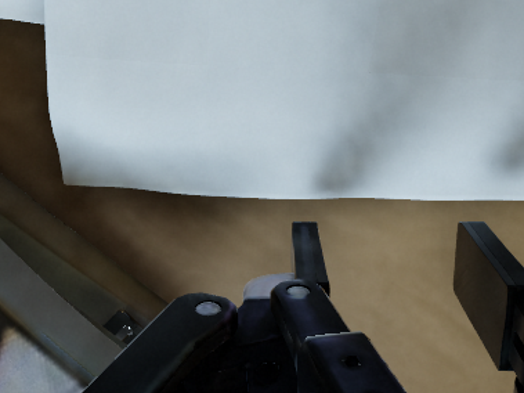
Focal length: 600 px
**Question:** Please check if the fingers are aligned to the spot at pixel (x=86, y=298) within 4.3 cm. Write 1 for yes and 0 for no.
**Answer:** 0

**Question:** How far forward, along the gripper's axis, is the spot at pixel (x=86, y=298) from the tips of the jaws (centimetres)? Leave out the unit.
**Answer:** 1.1

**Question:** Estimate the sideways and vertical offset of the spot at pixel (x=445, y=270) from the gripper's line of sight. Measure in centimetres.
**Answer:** 2.4 to the right, 1.6 down

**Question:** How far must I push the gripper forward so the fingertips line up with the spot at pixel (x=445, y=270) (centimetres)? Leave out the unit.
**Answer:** 2.0

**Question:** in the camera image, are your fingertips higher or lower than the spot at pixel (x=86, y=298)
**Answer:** higher

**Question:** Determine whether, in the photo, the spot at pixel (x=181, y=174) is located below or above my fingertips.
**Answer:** above

